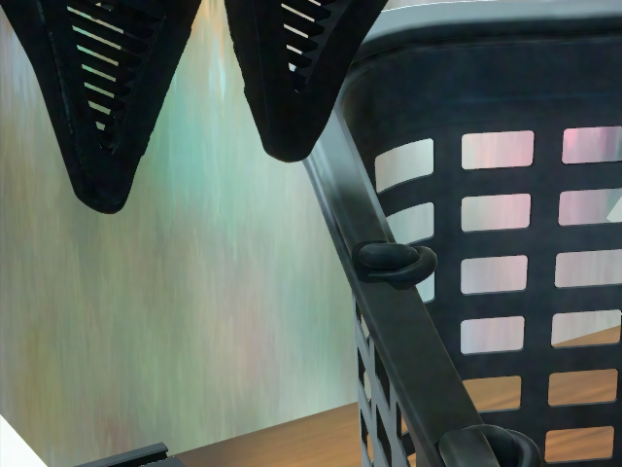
The spot at (529, 105) has a depth from the camera of 31.0 inches.
From the camera's viewpoint, the farther of the spot at (521, 463) and the spot at (433, 59) is the spot at (433, 59).
As for the spot at (392, 367) and the spot at (469, 237), the farther away is the spot at (469, 237).
Straight-line distance, the spot at (529, 105) to the spot at (392, 367): 8.7 inches.
The actual distance between the spot at (112, 206) and the spot at (469, 237) is close to 9.5 inches.
The distance between the camera and the spot at (112, 206) comes out to 22.9 inches.
